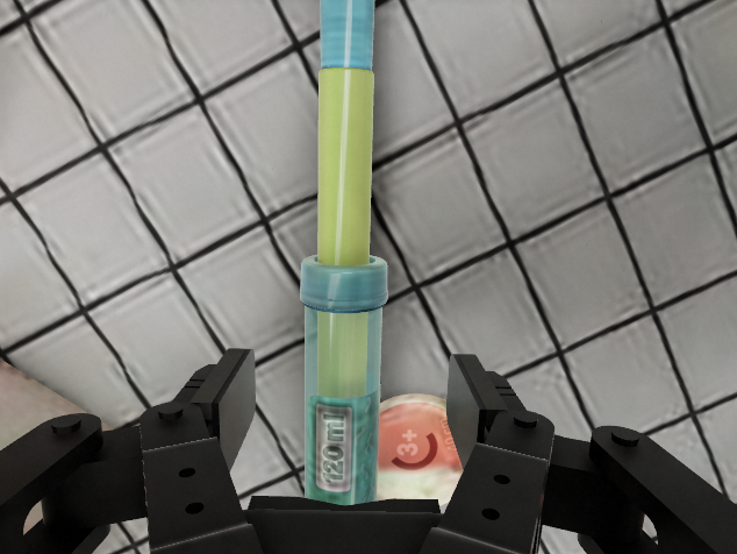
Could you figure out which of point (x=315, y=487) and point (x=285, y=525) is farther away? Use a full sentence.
Seen from the camera, of point (x=315, y=487) and point (x=285, y=525) the further one is point (x=315, y=487).
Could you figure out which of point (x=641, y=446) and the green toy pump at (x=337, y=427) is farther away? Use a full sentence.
Seen from the camera, of point (x=641, y=446) and the green toy pump at (x=337, y=427) the further one is the green toy pump at (x=337, y=427).
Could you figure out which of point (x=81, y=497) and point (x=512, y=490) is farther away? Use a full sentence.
Seen from the camera, of point (x=81, y=497) and point (x=512, y=490) the further one is point (x=81, y=497).
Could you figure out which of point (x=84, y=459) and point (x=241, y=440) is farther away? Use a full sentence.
Seen from the camera, of point (x=84, y=459) and point (x=241, y=440) the further one is point (x=241, y=440).
